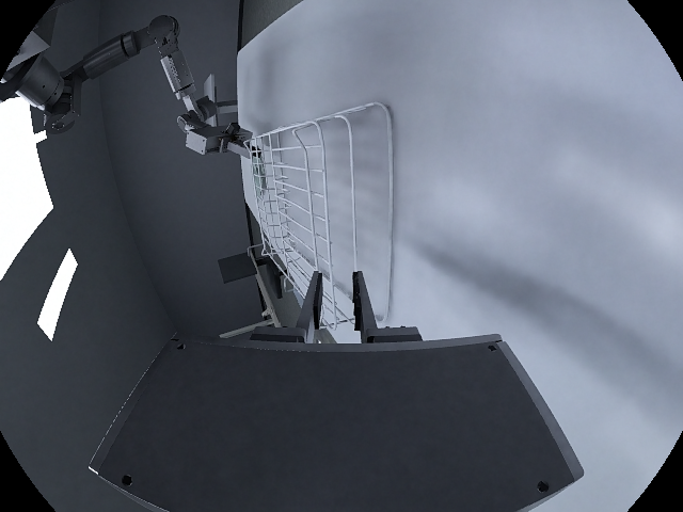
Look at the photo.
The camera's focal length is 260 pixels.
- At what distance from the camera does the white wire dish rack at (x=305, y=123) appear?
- 267 mm
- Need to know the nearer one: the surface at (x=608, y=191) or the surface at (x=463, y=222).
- the surface at (x=608, y=191)
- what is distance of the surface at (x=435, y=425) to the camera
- 71 mm
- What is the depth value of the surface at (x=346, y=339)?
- 535 mm
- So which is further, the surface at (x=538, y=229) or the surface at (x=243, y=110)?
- the surface at (x=243, y=110)
